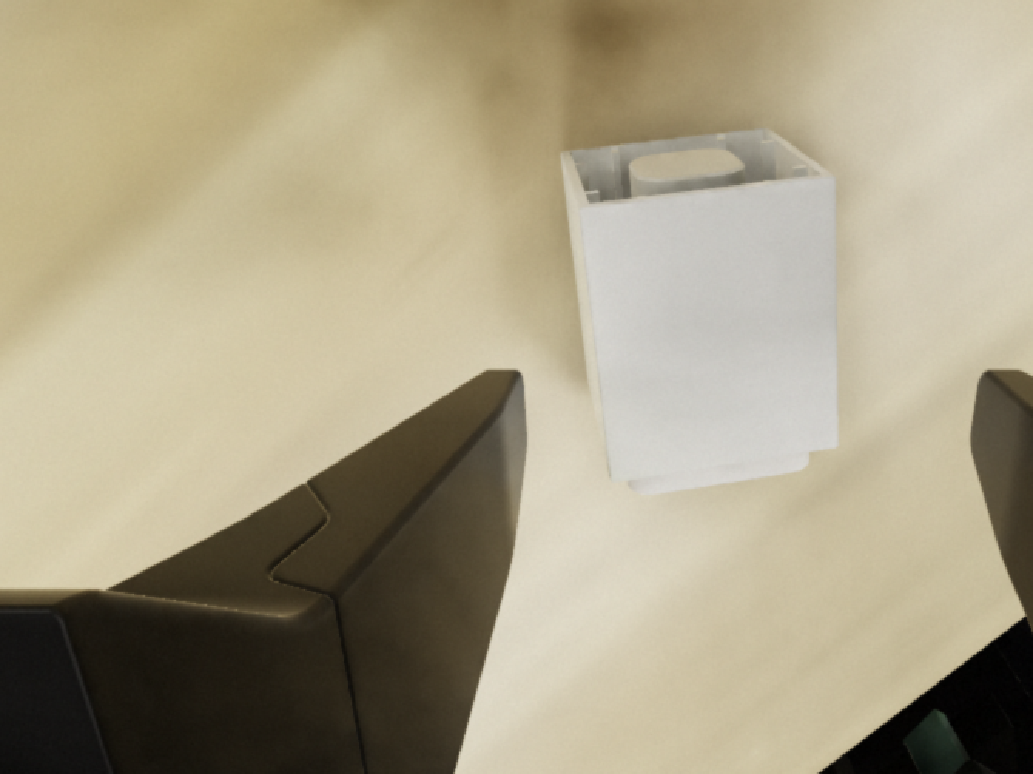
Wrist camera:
What does the white toy block at x=682, y=307 measure across (centimetres)?
Something like 3.3 centimetres.
Can u tell how long the white toy block at x=682, y=307 is
Measure in centimetres.
About 5.1 centimetres.
